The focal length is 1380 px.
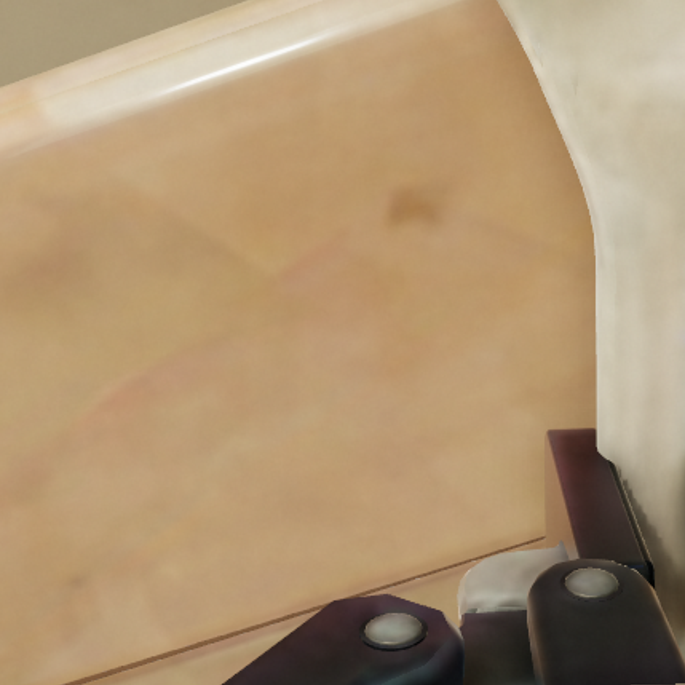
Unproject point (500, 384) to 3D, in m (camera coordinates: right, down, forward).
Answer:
(0.023, 0.006, 0.198)

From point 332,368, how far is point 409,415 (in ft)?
0.04

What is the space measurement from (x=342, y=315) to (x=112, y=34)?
261 millimetres

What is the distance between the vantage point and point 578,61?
0.465ft

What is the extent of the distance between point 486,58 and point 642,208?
0.05 m

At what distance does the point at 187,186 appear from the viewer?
0.19 metres

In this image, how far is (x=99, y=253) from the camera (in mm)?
193

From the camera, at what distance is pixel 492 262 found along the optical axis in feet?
0.63

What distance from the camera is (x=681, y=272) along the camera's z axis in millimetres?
148

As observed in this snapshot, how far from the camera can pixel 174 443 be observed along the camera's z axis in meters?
0.20

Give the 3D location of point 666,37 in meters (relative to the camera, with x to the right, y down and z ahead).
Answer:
(0.034, -0.032, 0.142)

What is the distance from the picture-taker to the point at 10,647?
0.21 metres

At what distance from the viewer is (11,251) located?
19.3 cm

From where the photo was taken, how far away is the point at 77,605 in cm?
21.2

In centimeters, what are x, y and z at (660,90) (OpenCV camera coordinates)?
(3.3, -2.6, 14.0)
